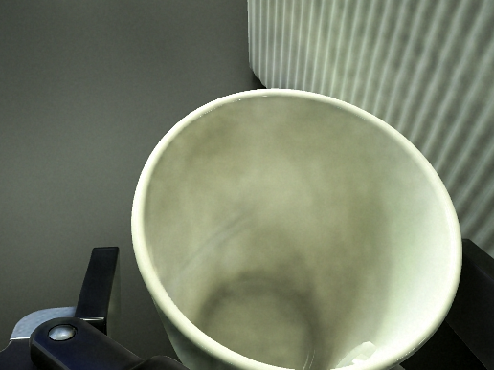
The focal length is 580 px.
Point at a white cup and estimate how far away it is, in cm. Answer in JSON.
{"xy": [317, 196], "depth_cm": 20.0}
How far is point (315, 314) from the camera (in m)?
0.234
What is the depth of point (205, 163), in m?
0.181
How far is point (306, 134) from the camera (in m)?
0.180
